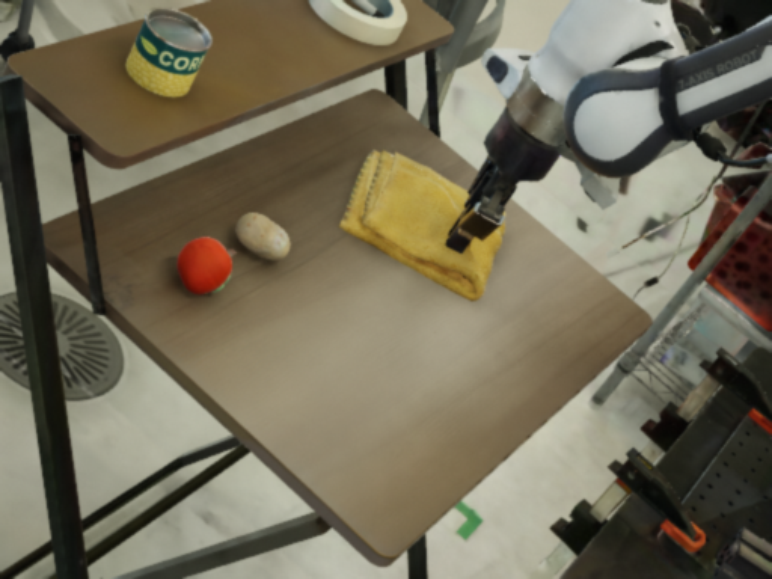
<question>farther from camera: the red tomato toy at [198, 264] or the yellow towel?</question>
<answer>the yellow towel</answer>
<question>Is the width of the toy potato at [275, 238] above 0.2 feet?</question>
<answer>no</answer>
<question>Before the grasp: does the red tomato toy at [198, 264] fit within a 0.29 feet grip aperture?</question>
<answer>yes</answer>
